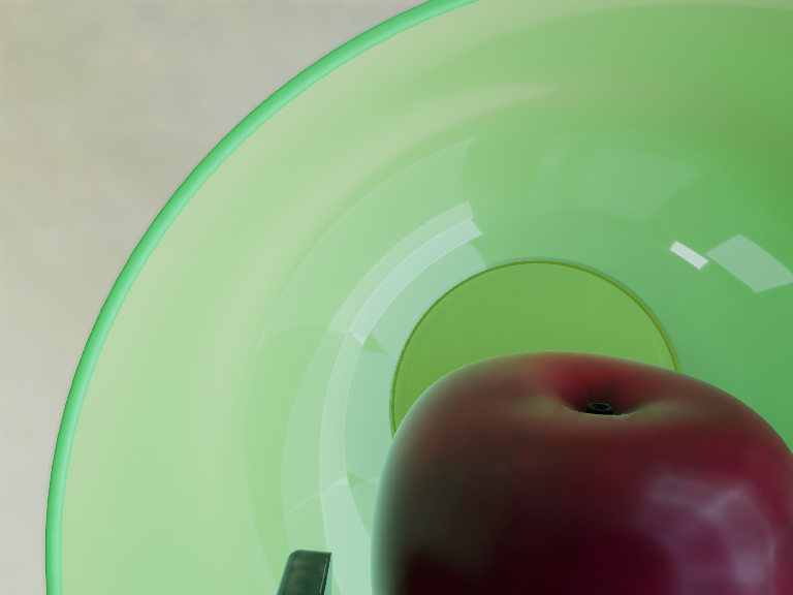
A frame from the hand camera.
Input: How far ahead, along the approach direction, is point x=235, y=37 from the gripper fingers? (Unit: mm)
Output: 45
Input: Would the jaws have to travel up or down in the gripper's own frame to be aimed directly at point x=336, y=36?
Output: up
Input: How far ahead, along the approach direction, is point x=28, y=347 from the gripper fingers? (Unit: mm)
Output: 45
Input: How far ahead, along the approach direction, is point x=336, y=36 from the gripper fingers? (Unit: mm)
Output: 45
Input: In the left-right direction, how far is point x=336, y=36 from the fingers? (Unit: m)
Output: left: 0.045
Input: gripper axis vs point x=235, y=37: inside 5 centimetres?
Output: No
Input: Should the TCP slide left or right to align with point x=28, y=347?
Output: left
